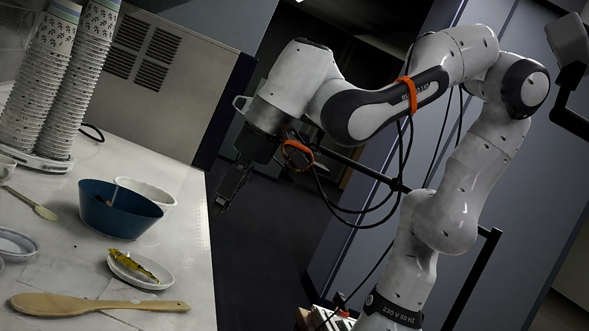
camera distance: the utensil at [44, 212] less than the point at [405, 232]? Write 1 for yes and 0 for no. Answer: 1
camera distance: the yellow sachet at [117, 253] less than the wooden spoon at [74, 306]? Write 1 for yes and 0 for no. Answer: 0
camera distance: the point at [166, 166] less than the blue bowl at [132, 223]? Write 1 for yes and 0 for no. Answer: 0
camera distance: the point at [159, 53] less than the point at [378, 99]? Write 1 for yes and 0 for no. Answer: 0
camera distance: the point at [322, 83] less than the point at [89, 112]? Write 1 for yes and 0 for no. Answer: 1
Can you tell how far the point at [84, 80] is from the camera in m? Answer: roughly 1.430 meters
Please determine how far apart the point at [84, 80] and the utensil at [44, 212] are. (in m) Answer: roughly 0.396 meters
Compute the norm of the vector from the wooden spoon at [74, 306] to the yellow sachet at [117, 253]. (in m) Answer: roughly 0.220 meters
